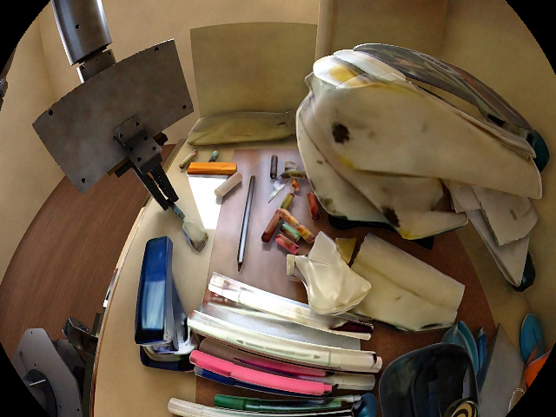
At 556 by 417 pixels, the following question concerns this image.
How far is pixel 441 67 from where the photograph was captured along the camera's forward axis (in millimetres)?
140

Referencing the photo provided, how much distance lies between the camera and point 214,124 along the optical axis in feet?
1.336

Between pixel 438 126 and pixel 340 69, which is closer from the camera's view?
pixel 438 126

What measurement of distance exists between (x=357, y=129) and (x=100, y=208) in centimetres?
180.7

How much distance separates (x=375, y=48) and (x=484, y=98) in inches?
5.62

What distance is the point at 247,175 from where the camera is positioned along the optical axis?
12.03 inches

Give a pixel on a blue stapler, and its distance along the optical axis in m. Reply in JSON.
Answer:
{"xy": [167, 311], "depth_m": 0.126}

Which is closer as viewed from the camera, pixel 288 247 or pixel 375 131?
pixel 375 131

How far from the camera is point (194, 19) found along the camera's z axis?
1056 mm

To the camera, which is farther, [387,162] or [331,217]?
[331,217]

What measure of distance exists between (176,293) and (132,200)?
1503 millimetres

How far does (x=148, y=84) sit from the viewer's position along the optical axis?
141 mm

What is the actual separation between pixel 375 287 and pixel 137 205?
154.1cm

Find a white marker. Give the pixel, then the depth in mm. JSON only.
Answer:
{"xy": [287, 349], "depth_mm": 125}

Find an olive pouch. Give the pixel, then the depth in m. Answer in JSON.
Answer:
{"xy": [228, 123], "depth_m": 0.404}

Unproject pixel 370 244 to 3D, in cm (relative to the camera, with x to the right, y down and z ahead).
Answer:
(9.2, 3.6, 19.6)

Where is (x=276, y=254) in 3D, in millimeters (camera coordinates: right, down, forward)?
(-1, 47, 215)

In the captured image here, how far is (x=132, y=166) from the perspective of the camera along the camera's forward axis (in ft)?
0.563

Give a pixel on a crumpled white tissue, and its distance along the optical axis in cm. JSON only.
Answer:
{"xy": [314, 271], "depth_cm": 16.5}

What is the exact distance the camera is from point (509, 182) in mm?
135

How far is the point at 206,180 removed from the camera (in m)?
0.296
